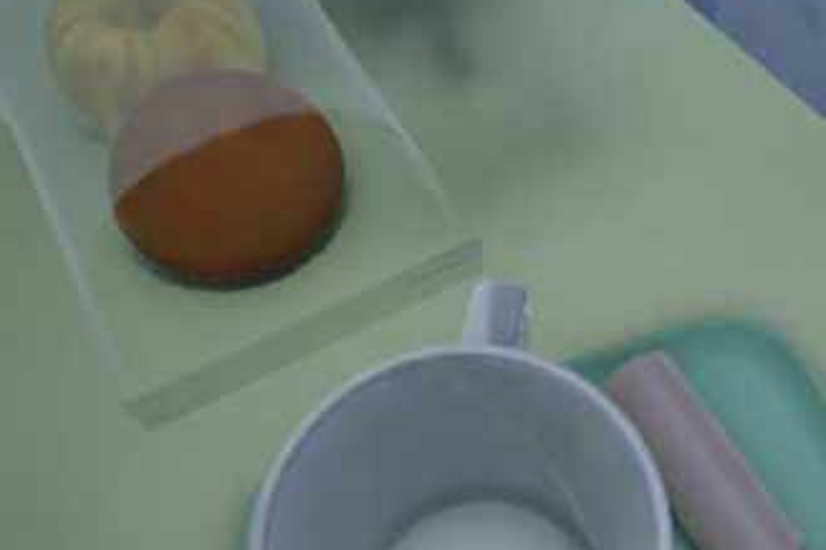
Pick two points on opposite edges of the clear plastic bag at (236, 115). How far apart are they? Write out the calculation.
Actual size ≈ 13.1 cm
Edge pixels: (45, 211), (353, 58)
Size in the image = sqrt((353 - 45)^2 + (211 - 58)^2) = 344 px
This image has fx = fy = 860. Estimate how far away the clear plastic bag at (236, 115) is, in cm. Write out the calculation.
Distance from the camera = focal length * actual size / size in the image = 860 * 13.1 / 344 = 32.8 cm
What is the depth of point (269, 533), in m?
0.203
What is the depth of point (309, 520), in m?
0.231
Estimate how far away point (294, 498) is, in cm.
21.8
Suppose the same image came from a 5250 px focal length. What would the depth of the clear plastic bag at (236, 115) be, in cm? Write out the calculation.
Distance from the camera = focal length * actual size / size in the image = 5250 * 13.1 / 344 = 199.9 cm
